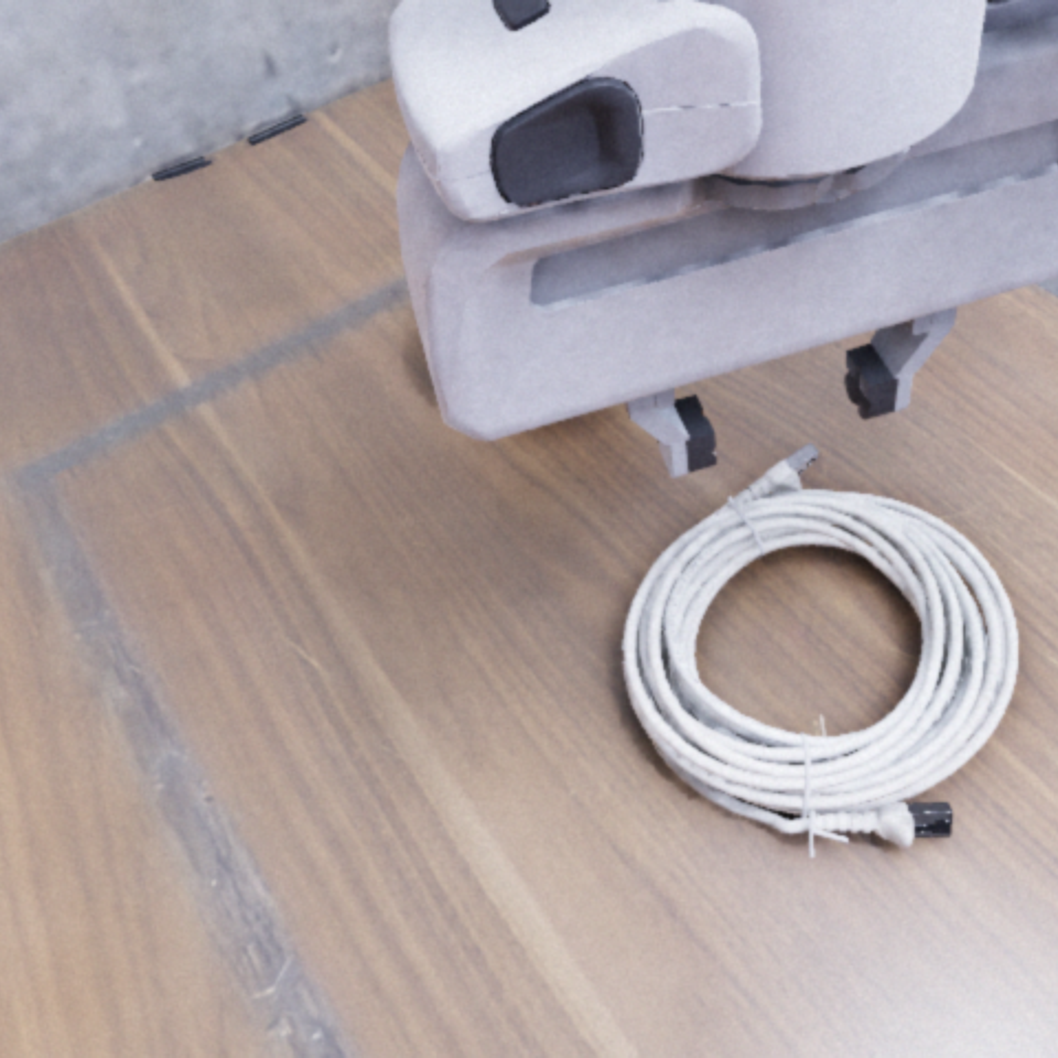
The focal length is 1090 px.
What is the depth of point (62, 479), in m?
0.555
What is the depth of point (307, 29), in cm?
73.2
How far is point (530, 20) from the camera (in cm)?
21.9
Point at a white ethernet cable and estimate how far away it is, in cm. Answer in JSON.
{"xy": [911, 759], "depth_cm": 39.1}
